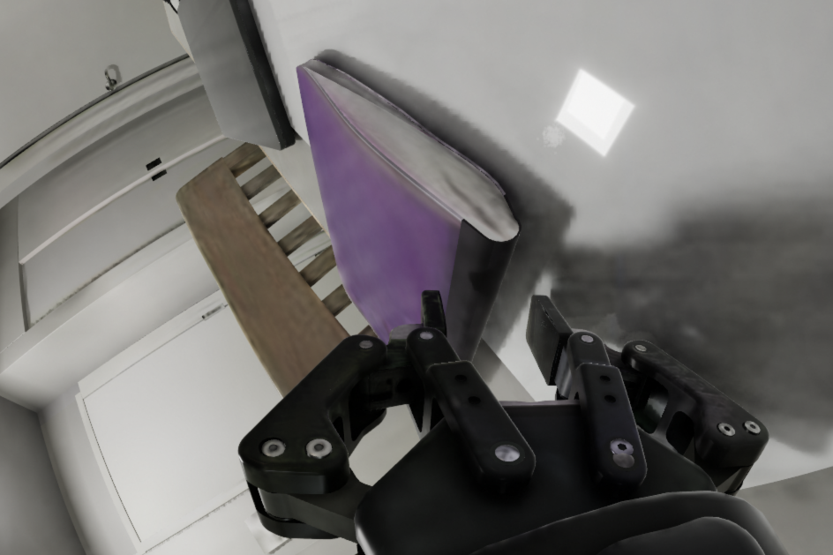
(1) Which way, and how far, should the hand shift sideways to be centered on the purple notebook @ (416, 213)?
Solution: left 28 mm
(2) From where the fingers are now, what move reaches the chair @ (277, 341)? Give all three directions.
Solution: left 179 mm / down 149 mm / forward 232 mm
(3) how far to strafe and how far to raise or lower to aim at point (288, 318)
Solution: left 167 mm / down 131 mm
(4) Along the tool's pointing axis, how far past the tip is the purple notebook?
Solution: 13 mm
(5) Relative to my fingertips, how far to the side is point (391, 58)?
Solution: left 40 mm
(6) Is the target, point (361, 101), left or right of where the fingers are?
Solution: left
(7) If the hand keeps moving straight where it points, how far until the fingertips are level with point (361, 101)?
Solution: 53 mm
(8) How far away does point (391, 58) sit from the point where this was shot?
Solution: 165 mm
